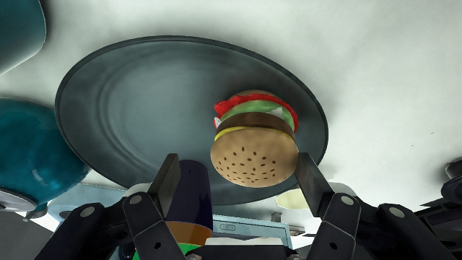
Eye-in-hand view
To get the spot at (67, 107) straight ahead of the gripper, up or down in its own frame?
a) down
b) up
b)
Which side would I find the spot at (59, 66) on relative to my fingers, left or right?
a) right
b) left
b)
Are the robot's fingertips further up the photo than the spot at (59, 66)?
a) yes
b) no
b)
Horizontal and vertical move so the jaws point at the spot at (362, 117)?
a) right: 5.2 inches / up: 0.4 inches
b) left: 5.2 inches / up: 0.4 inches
a)
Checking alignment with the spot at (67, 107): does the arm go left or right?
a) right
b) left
b)
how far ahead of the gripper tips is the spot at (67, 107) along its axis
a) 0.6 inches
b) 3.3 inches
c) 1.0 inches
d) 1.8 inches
a)
